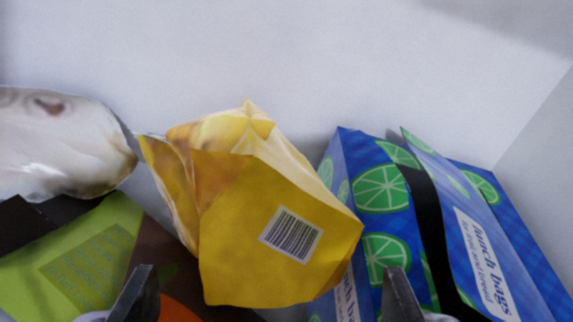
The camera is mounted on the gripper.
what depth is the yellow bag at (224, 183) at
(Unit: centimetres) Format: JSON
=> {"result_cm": 20.6}
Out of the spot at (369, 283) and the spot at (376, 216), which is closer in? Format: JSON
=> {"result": "spot at (369, 283)"}
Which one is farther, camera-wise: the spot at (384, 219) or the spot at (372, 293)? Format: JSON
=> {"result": "spot at (384, 219)"}
